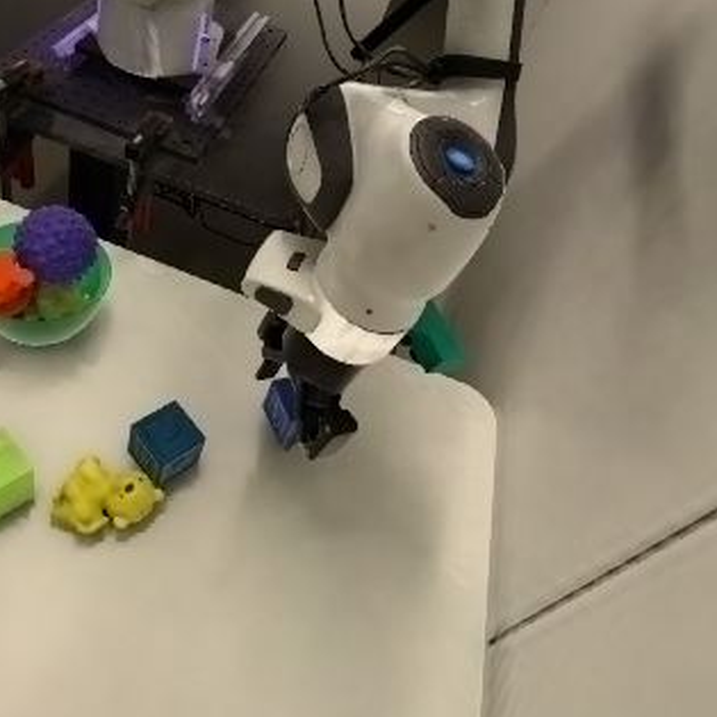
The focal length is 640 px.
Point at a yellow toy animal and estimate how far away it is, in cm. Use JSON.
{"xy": [92, 495], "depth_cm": 59.4}
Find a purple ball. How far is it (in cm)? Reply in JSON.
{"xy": [71, 253], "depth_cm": 63.6}
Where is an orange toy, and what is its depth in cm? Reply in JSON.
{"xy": [3, 278], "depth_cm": 63.2}
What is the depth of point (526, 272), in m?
0.936
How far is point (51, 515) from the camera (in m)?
0.589
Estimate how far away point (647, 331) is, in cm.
56.5
